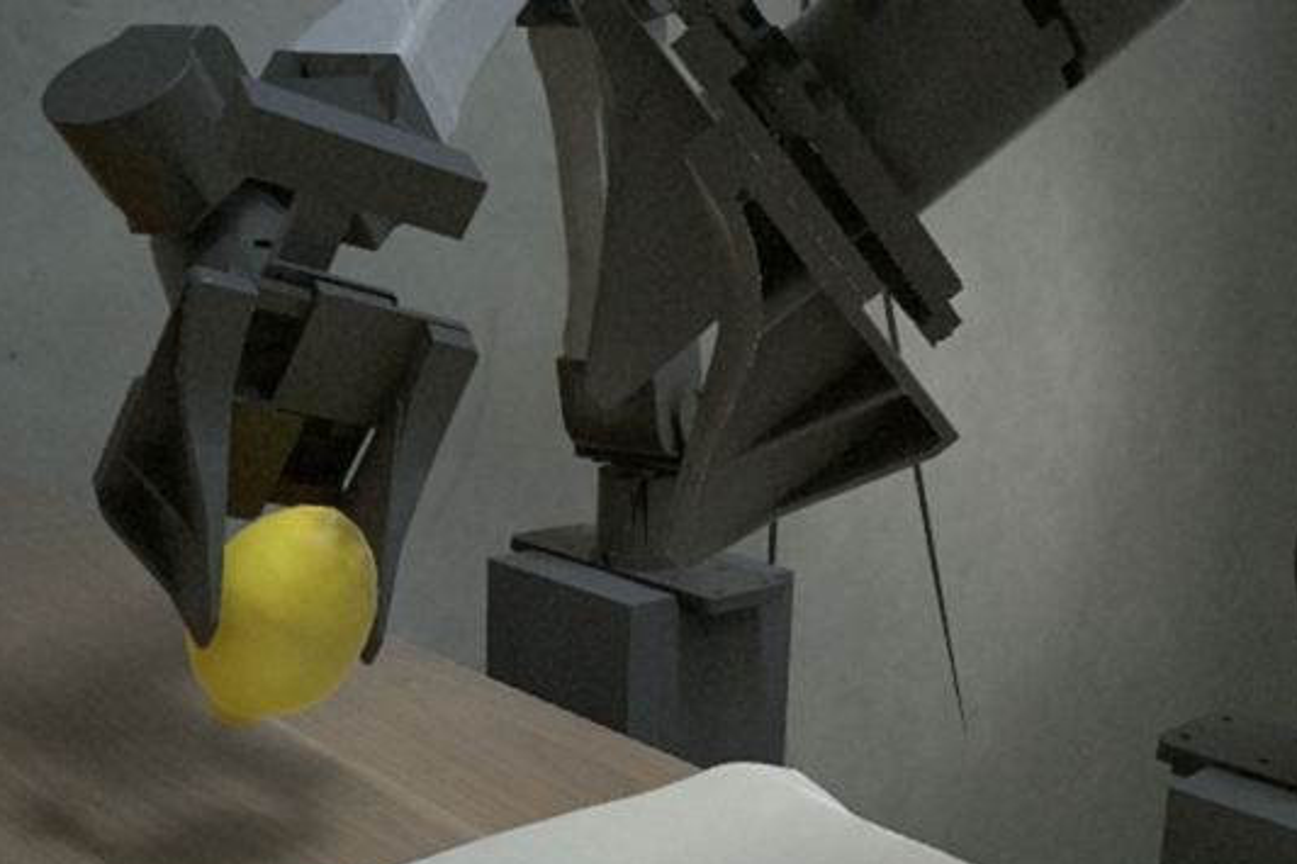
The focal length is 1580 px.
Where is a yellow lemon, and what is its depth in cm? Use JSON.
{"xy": [312, 560], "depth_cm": 52.6}
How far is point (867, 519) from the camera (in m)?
1.939
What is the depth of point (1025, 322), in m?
2.105
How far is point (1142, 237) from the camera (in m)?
2.275
